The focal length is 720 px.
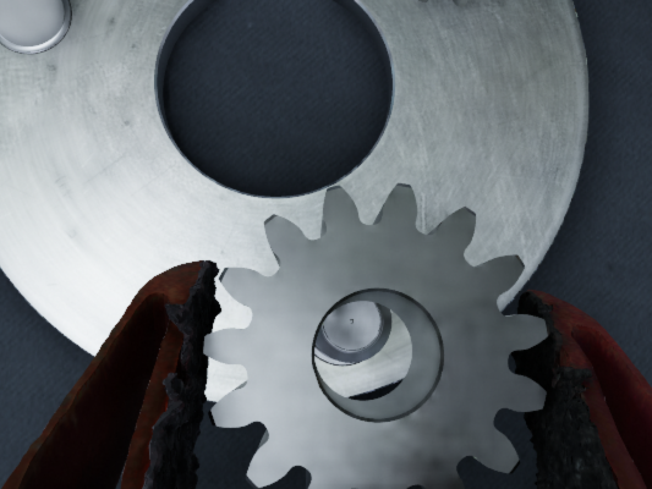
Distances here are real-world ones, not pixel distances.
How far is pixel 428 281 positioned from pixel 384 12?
89 mm

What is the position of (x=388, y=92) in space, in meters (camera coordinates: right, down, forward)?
(0.014, -0.035, 0.163)

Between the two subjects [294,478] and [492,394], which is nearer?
[492,394]

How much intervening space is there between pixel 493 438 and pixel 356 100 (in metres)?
0.10

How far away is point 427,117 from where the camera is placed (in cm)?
15.4

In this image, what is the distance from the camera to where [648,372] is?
0.516 ft

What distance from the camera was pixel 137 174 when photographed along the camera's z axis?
150mm

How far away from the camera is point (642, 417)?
0.267 ft

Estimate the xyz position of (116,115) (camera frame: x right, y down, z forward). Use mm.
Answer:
(-44, -27, 152)

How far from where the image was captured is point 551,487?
84 millimetres

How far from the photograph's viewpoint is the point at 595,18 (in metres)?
0.17

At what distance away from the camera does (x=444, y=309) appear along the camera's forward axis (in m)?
0.09

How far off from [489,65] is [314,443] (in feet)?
0.34

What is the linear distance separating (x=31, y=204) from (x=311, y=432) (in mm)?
92

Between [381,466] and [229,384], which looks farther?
[229,384]

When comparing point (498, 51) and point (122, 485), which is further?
point (498, 51)

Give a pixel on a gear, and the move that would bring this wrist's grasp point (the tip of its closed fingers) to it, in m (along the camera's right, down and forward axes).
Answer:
(448,382), offset (0.009, 0.006, -0.021)

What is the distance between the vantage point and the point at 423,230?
0.496 feet
